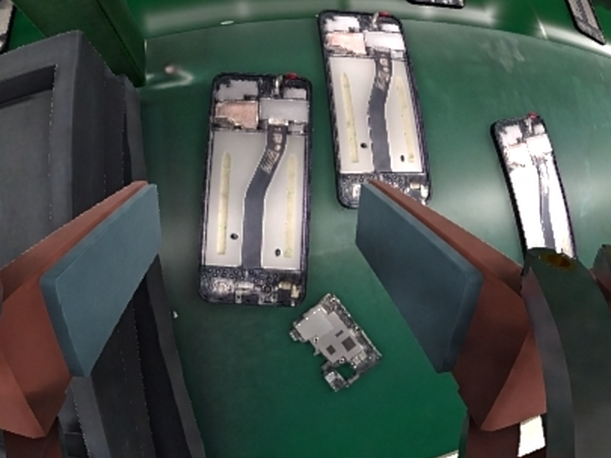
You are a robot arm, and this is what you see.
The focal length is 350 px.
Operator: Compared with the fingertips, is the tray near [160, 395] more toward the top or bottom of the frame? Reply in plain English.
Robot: The tray near [160, 395] is nearer the bottom of the frame than the fingertips.
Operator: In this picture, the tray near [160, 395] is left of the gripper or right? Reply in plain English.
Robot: left
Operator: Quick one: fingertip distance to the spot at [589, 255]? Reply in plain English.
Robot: Close to 373 mm.
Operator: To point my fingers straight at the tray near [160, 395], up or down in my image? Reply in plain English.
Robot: Nudge it down.
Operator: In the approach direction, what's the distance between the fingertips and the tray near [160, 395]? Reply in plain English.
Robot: I'd say 50 mm.
